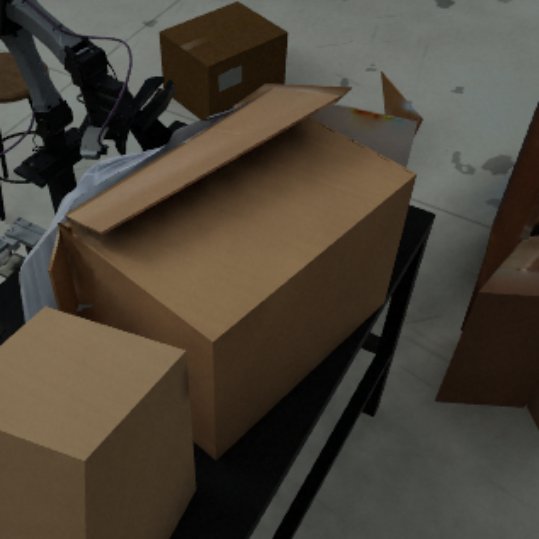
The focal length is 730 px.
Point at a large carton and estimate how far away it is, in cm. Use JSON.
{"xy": [266, 218], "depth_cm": 127.3}
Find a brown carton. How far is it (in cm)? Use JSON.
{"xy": [55, 529], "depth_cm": 101.3}
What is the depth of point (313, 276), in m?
1.249
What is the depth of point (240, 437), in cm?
140.9
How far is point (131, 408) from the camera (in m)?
0.999
